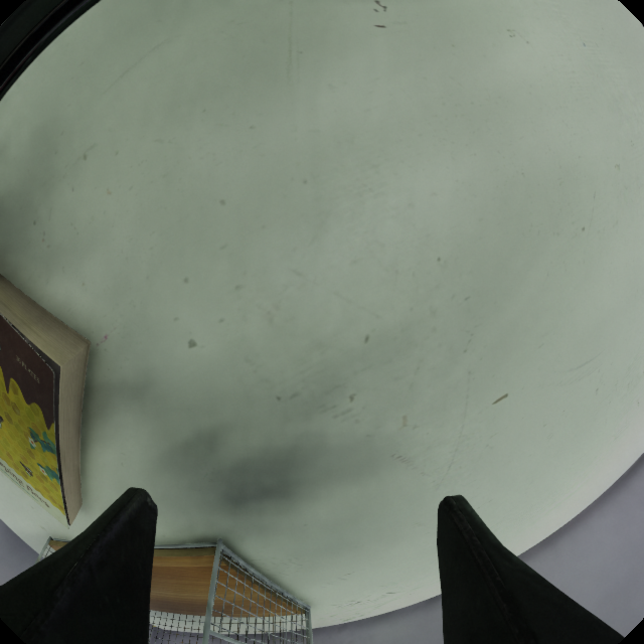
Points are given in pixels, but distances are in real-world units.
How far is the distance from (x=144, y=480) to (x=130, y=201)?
0.182 m

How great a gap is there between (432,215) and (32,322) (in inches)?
8.60

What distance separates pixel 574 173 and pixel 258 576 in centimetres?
40.3

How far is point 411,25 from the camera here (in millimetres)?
94

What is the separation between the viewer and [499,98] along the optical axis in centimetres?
10.9

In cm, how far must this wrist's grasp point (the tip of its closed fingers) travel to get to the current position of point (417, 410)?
10.7

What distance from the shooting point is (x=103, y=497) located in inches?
6.93

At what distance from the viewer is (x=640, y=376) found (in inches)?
7.38

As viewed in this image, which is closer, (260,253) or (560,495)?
(260,253)

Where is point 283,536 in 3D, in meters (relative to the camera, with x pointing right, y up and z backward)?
(-0.031, -0.170, -0.196)

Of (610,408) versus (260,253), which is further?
(610,408)

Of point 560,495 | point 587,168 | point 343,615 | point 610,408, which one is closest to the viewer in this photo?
point 587,168

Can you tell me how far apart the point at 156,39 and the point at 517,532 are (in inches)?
20.89

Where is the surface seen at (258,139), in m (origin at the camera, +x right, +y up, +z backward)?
(-0.028, 0.079, -0.112)

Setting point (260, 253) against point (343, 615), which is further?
point (343, 615)

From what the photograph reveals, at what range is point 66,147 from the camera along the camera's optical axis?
0.326 feet

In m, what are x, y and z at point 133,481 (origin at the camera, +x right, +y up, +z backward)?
(-0.138, -0.117, -0.169)

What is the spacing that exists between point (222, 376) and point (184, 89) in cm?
14.4

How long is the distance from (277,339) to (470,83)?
166 mm

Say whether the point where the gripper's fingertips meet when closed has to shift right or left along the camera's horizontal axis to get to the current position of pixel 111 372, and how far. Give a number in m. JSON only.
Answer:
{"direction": "left", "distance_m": 0.112}

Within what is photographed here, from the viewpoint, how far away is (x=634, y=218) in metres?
0.133

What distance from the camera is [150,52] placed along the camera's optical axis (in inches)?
3.51

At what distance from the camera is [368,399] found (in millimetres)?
157

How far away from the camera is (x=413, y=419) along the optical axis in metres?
0.164

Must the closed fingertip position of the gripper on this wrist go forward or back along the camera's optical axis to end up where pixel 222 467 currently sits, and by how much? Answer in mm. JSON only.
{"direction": "forward", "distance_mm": 90}

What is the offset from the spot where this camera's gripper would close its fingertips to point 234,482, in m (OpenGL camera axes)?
(-0.049, -0.040, -0.095)

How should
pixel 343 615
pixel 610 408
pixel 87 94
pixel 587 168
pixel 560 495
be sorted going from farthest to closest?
pixel 343 615 > pixel 560 495 > pixel 610 408 > pixel 587 168 > pixel 87 94
